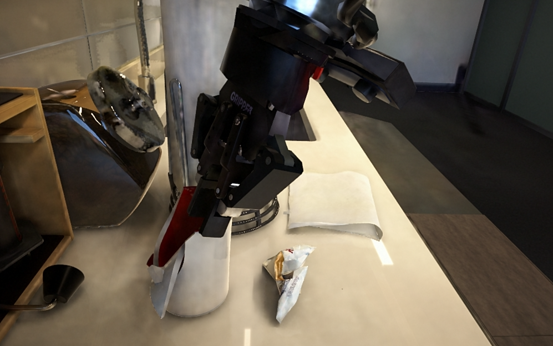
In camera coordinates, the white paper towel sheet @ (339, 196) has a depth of 62 cm.
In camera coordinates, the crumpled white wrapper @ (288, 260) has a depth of 42 cm.
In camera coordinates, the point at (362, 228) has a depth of 54 cm.
